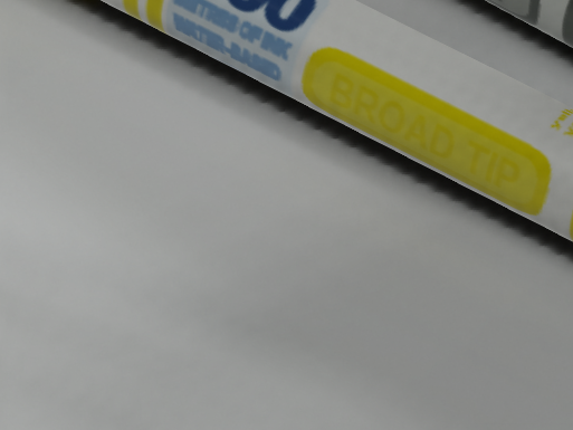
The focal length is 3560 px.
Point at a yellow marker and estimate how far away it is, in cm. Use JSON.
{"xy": [466, 112], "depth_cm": 42.5}
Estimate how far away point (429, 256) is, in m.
0.418
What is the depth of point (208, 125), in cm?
43.2
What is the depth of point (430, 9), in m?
0.471
